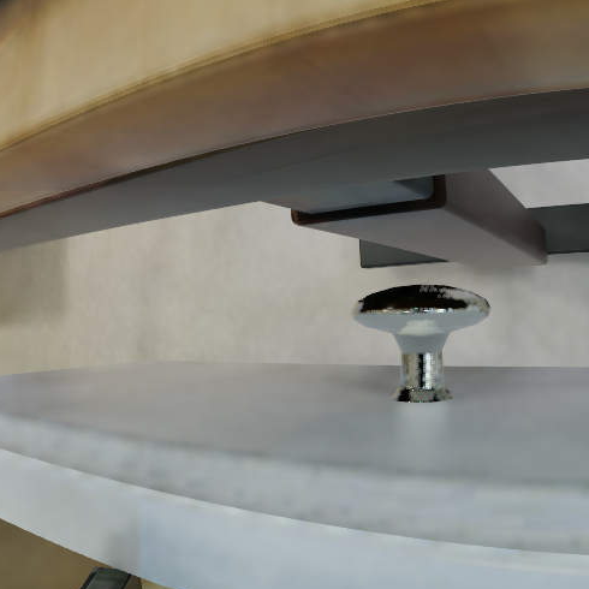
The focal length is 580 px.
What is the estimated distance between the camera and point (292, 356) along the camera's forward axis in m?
1.073

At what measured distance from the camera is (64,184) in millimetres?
117

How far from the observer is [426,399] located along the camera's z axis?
119 mm

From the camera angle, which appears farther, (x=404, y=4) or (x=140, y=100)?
(x=140, y=100)

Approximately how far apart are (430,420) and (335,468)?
0.112ft

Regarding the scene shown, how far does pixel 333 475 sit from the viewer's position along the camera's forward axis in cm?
6.9

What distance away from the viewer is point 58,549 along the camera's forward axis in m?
0.178

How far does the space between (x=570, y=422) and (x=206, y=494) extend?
0.061 m

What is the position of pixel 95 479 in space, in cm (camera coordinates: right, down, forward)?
(-3.1, 2.8, 8.2)

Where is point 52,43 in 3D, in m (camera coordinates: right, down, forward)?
(-0.039, -0.040, 0.081)

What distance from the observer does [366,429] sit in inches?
3.66

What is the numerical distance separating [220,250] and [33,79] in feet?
3.576

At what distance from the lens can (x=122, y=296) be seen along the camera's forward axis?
132.0 centimetres

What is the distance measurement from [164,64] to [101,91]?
12 mm

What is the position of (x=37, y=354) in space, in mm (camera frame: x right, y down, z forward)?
(-720, 161, 1507)

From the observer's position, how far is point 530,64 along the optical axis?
63 millimetres

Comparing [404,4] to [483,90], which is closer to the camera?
[404,4]

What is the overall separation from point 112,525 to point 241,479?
0.023 m

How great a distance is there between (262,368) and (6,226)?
0.104 metres

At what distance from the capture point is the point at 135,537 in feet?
0.252
